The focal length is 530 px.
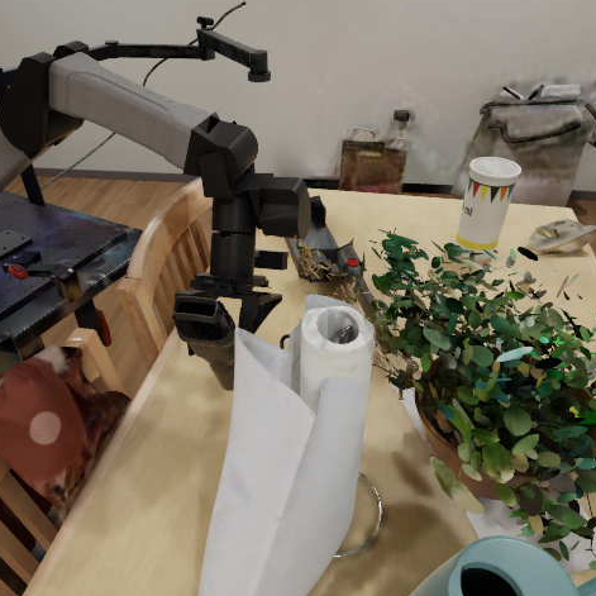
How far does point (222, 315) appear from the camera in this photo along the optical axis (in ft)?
1.940

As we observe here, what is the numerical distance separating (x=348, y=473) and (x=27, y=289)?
61.2cm

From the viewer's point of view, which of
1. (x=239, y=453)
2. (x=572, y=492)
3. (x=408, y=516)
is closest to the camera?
(x=239, y=453)

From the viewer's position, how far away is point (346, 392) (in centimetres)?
44.2

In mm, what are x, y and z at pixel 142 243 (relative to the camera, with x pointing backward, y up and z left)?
(-896, 92, 267)

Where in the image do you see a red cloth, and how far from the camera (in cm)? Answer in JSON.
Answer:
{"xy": [79, 416], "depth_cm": 63.3}

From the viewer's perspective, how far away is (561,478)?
1.652 feet

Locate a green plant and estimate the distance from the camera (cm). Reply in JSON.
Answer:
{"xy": [546, 430], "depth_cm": 60.3}

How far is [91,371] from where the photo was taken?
0.709m

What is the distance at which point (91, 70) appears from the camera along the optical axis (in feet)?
2.015

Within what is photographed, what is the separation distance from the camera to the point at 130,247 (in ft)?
3.156

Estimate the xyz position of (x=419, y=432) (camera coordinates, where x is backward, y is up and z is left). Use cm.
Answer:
(-70.4, -18.0, -16.2)

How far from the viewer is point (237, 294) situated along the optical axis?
64.2cm

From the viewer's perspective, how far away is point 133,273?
2.705 ft

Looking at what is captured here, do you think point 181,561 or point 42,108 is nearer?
point 181,561

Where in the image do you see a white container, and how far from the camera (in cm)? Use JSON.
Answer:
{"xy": [477, 223], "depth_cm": 101.5}

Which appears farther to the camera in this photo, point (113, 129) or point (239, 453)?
point (113, 129)

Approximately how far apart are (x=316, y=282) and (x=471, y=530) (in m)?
0.519

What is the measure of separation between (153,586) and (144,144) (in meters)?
0.494

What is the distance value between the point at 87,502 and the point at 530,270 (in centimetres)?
86.6

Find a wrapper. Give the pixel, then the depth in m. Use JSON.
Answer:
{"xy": [556, 243], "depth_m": 1.065}
